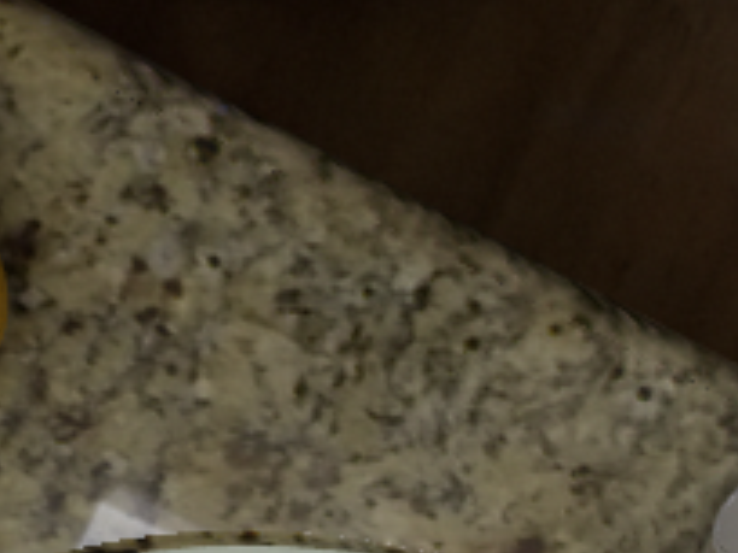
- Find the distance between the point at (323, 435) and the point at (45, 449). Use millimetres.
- 84mm.
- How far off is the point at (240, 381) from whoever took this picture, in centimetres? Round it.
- 44cm.
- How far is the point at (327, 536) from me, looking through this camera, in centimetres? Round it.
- 44cm.
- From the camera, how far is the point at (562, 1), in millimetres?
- 1250mm.
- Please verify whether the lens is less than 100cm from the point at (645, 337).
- Yes.
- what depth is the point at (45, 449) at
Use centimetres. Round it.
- 44cm.
